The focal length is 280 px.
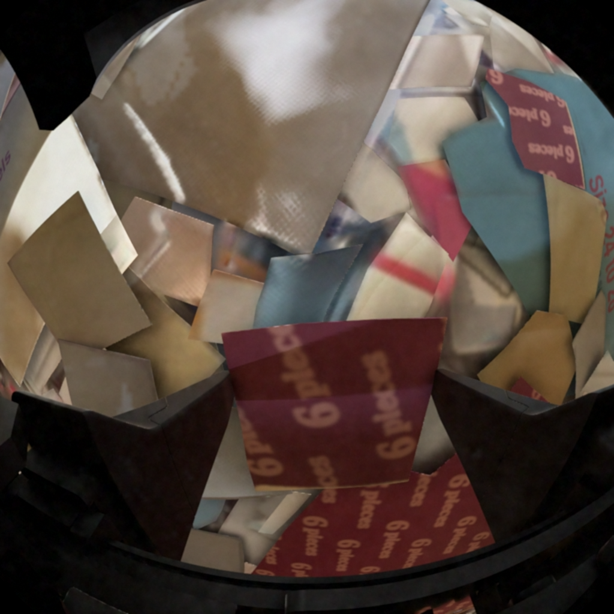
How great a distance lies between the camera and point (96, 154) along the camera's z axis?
0.417 ft

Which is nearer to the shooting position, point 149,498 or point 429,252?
point 149,498

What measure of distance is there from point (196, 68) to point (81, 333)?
16.8 cm

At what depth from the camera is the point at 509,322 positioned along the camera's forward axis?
0.459 ft

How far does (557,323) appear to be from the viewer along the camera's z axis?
0.435ft

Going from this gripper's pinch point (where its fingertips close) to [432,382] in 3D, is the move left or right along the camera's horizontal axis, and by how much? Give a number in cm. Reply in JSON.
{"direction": "right", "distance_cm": 4.1}

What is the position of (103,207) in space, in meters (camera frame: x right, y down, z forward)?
(-0.092, -0.045, 0.099)

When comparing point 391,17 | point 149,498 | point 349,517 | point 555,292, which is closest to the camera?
point 149,498

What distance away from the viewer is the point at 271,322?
0.484 feet

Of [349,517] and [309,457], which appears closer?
[309,457]

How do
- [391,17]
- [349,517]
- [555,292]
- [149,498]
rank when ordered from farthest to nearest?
[349,517], [555,292], [391,17], [149,498]

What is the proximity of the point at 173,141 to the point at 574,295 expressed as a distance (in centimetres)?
27.6

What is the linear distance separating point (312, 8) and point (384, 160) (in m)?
0.109

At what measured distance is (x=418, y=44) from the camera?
102 mm

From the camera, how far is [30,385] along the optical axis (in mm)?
153

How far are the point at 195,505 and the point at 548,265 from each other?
0.219m

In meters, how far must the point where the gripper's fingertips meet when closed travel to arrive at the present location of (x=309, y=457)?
0.037

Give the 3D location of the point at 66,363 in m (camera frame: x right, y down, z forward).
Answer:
(-0.146, 0.034, 0.125)

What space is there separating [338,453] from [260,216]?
0.115m

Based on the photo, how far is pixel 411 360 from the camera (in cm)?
10.2

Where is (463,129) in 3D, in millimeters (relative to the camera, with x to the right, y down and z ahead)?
(87, -98, 118)

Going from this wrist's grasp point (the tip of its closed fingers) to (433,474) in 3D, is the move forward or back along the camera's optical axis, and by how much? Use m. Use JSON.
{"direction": "forward", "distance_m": 0.037}

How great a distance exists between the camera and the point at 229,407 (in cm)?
9.9

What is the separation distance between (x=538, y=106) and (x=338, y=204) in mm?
167

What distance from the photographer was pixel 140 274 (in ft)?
0.459

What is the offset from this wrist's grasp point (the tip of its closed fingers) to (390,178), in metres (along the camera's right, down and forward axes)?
(0.033, -0.098, 0.024)

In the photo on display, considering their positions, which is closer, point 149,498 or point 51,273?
point 149,498
